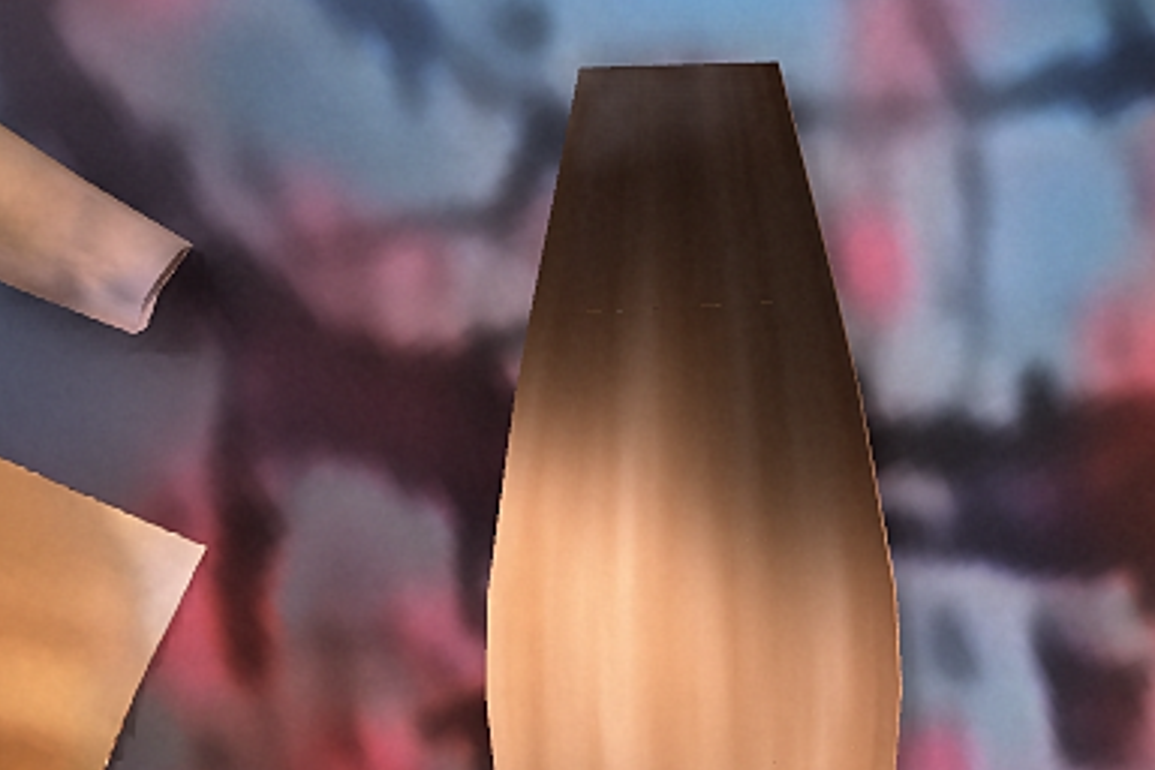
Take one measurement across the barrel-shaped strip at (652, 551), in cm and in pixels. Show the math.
Physical size ≈ 3.1 cm
Endpoints: (493, 551), (889, 551)
Size in pixels = 889 − 493 = 396 px
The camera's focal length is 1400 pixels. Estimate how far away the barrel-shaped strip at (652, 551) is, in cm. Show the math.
Distance from the camera = focal length × physical size ÷ size in pixels = 1400 × 3.1 ÷ 396 = 11.0 cm
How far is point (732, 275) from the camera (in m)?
0.106
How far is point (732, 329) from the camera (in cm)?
10.7
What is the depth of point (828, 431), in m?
0.108
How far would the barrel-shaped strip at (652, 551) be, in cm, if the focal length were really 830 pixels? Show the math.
Distance from the camera = focal length × physical size ÷ size in pixels = 830 × 3.1 ÷ 396 = 6.5 cm
